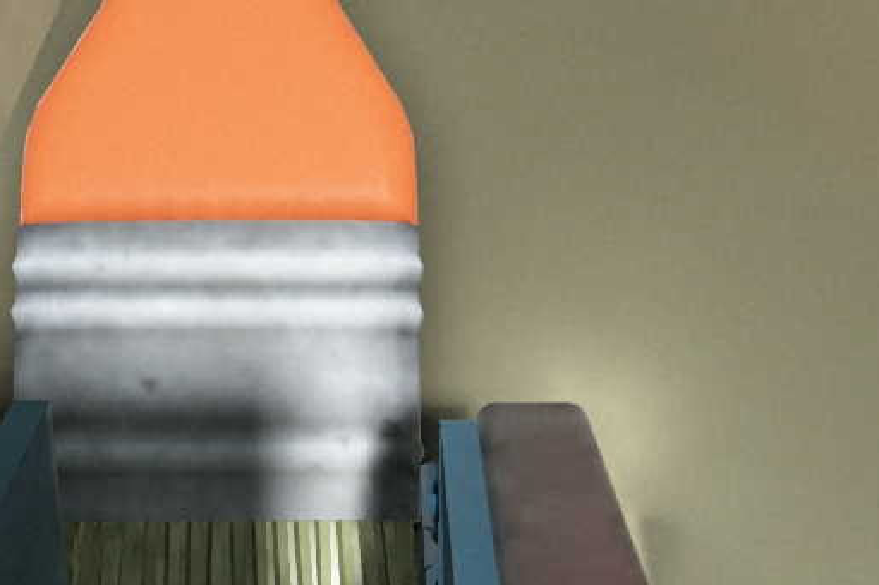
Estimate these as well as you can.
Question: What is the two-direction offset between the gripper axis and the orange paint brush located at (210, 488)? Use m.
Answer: left by 0.006 meters; down by 0.014 meters

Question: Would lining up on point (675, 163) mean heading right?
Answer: yes

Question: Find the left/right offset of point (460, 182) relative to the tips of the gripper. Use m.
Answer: right by 0.015 meters

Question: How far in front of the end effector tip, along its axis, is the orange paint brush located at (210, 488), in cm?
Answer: 3.8 centimeters

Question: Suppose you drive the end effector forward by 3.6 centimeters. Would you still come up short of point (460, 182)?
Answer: yes

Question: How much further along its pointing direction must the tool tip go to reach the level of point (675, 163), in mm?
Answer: 66 millimeters

